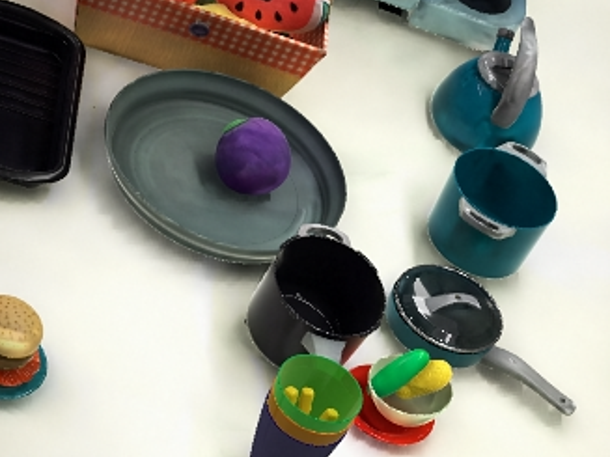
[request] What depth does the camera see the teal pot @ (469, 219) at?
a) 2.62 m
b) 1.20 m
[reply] a
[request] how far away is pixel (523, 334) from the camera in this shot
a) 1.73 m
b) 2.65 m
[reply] b
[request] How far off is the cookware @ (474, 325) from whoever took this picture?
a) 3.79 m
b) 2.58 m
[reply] b
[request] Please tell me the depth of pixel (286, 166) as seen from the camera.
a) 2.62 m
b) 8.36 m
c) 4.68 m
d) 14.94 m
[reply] a
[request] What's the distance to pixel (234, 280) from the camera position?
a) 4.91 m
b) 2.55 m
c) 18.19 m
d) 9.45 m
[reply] b
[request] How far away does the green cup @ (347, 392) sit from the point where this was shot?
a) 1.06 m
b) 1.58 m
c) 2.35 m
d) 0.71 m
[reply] c
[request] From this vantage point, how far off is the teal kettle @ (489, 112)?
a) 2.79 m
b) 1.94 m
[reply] a
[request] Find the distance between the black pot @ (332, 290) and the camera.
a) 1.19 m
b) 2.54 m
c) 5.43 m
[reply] b
